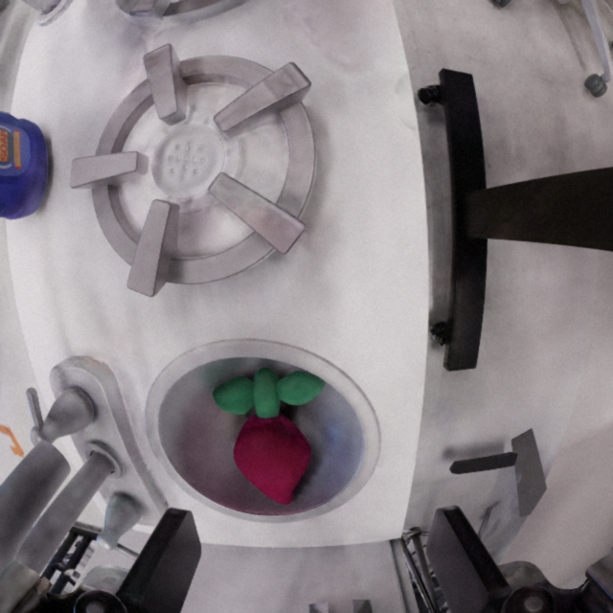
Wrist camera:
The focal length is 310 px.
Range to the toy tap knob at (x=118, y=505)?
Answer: About 170 millimetres.
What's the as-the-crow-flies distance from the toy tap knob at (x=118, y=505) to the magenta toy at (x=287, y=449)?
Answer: 145 millimetres
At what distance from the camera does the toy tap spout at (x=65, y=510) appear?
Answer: I'd estimate 115 millimetres.
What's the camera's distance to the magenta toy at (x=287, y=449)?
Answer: About 200 millimetres.
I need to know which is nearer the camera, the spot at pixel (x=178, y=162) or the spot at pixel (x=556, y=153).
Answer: Pretty sure it's the spot at pixel (x=178, y=162).
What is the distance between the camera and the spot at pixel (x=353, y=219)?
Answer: I'd say 154 millimetres.
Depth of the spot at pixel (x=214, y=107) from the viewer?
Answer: About 130 millimetres.
